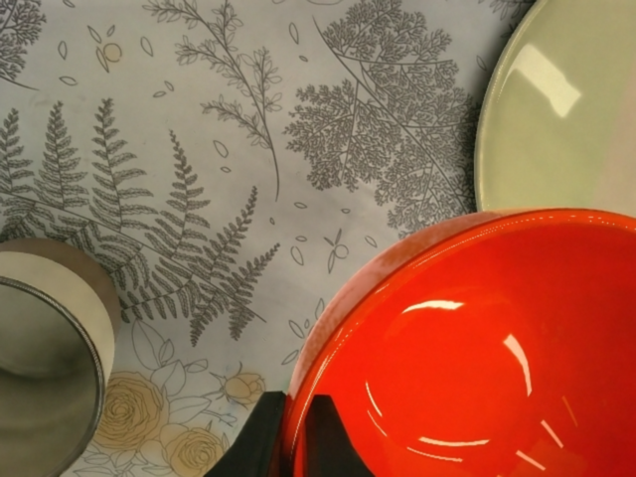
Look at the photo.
quick q: point (612, 458) farther from cam than point (454, 111)? Write 1 for yes and 0 for no. 0
What depth would a depth sensor at the camera report for point (57, 24), in metres? Use a full sentence. Point (57, 24) is at a depth of 0.253 metres.
Find the distance between point (454, 315) and the camera. I need it in metres. Use a full sentence. Point (454, 315) sits 0.177 metres from the camera.
What distance is point (291, 100) from the camera at, in metres? Use a full sentence. The z-distance from the camera to point (291, 100) is 0.276 metres.
Quick check: how far is point (454, 111) from point (291, 100), in metres? Use a full sentence. Between point (454, 111) and point (291, 100), the distance is 0.077 metres.
Checking: how far is point (107, 263) from my camera right now, in metres? Use a full sentence. Looking through the camera, point (107, 263) is about 0.274 metres away.
Calculate the distance from point (495, 74) to point (57, 24). I need it in metres. Use a full sentence. The distance of point (495, 74) from point (57, 24) is about 0.186 metres.
Depth to point (495, 74), please. I need it in metres. Use a full sentence. From the look of it, point (495, 74) is 0.275 metres from the camera.
